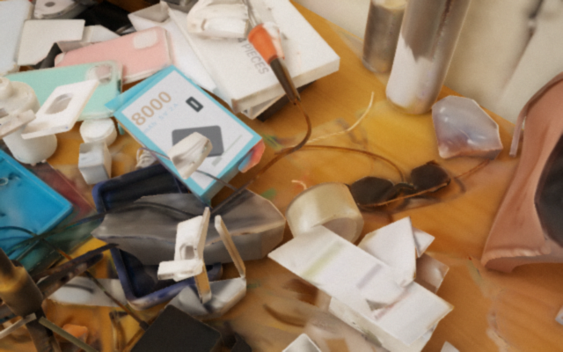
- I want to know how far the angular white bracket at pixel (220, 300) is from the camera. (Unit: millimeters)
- Approximately 548 mm.
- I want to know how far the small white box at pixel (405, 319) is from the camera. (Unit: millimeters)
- Approximately 483 mm.
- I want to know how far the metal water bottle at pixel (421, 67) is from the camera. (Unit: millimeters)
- Approximately 667 mm.
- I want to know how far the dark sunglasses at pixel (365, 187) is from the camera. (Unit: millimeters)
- Approximately 656 mm.
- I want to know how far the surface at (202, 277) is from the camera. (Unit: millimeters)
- Approximately 510 mm.
